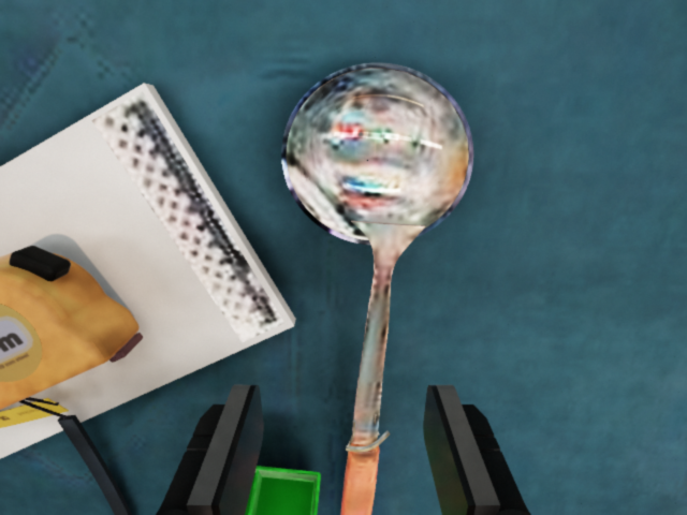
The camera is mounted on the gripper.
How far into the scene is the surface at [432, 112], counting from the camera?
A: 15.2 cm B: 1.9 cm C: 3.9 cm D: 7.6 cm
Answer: A
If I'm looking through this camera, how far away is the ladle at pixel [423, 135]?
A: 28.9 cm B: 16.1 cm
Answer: B
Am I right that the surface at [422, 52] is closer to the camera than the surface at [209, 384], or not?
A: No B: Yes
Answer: B
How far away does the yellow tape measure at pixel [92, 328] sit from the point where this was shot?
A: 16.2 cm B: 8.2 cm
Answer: A
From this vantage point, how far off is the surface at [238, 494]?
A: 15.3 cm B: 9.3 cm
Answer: B
